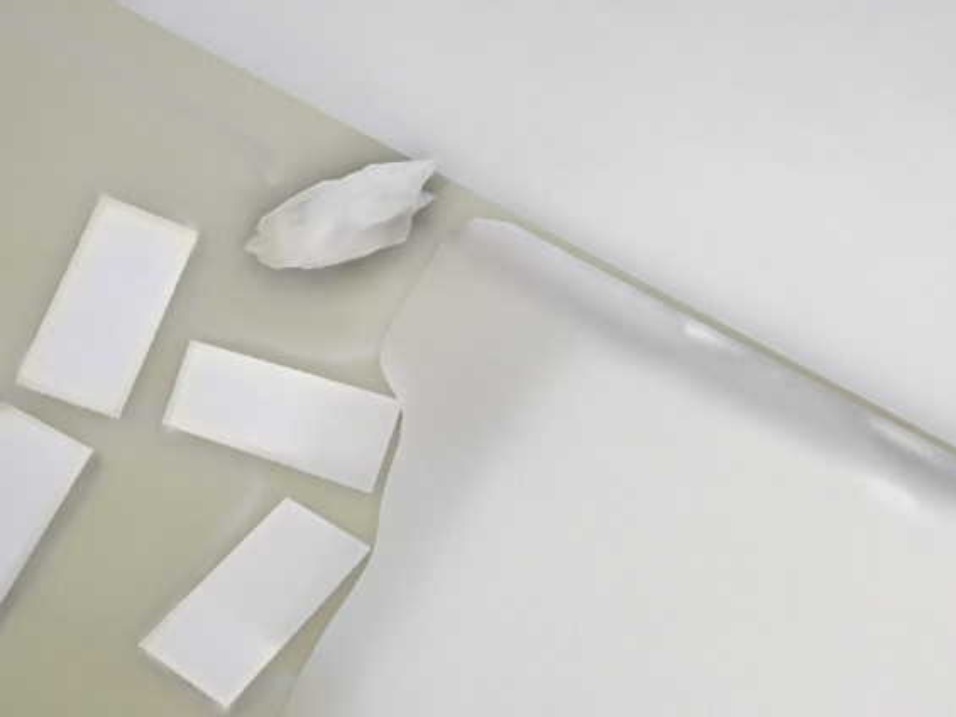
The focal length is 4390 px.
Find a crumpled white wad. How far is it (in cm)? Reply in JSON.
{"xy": [308, 234], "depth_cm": 145.9}
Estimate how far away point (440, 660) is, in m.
1.404
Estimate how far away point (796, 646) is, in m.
1.418
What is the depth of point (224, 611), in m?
1.408
